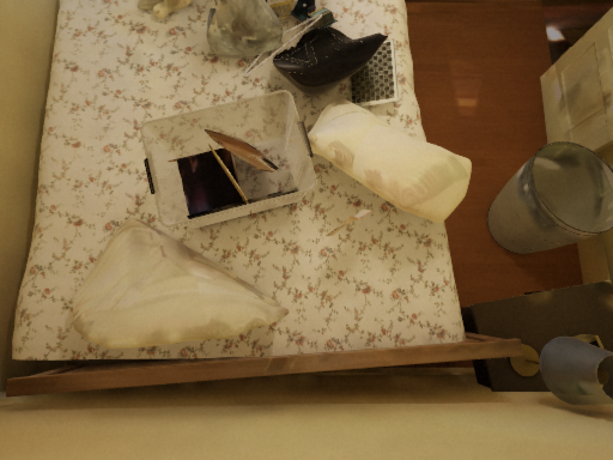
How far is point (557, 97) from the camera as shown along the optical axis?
91.64 inches

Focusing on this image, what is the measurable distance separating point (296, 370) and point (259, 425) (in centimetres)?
21.8

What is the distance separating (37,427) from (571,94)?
296.3 cm

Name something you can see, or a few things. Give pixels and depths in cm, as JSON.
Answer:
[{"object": "pillow", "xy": [152, 271], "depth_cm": 127.4}, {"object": "lamp", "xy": [569, 376], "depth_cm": 117.2}, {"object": "grey plastic bag", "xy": [242, 26], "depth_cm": 146.9}, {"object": "grey bin", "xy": [570, 211], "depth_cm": 217.1}, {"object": "thin brown panel", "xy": [254, 159], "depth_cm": 131.0}, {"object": "black bag", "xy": [316, 61], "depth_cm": 143.2}]

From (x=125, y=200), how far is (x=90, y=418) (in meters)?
0.795

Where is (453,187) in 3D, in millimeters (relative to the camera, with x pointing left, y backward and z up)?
(-539, -1352, 156)

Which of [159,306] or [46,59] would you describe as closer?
[159,306]

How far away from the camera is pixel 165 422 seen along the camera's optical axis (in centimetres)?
107.3

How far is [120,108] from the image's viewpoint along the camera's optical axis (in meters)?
1.586

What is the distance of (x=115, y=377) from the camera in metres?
1.194

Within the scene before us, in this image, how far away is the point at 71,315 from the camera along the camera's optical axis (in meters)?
1.404

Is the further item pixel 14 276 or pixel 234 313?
pixel 14 276

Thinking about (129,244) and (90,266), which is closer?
(129,244)

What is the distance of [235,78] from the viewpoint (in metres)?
1.621

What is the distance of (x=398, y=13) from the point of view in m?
1.676

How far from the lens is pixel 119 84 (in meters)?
1.608

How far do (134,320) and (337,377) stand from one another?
3.443 feet

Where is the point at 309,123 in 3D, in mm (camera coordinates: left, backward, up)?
(-13, -1573, 453)
